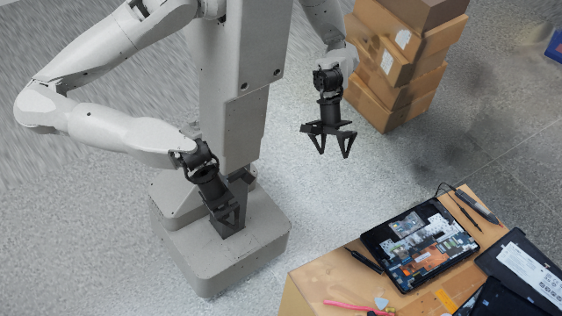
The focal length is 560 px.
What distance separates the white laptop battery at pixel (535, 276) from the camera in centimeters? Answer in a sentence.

The z-distance from the camera to the white laptop battery at pixel (535, 276) is 156 cm.

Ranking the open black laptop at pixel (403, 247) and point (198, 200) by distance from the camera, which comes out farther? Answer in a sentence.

Of the open black laptop at pixel (403, 247) and point (198, 200), the one with the larger depth is point (198, 200).

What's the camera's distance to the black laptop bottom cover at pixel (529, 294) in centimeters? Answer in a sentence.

The distance between the camera and the black laptop bottom cover at pixel (529, 294) comes out to 153 cm.

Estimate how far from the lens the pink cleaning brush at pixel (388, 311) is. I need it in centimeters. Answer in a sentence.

The distance between the camera and the pink cleaning brush at pixel (388, 311) comes out to 144 cm.

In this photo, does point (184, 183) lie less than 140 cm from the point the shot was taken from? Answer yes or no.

No

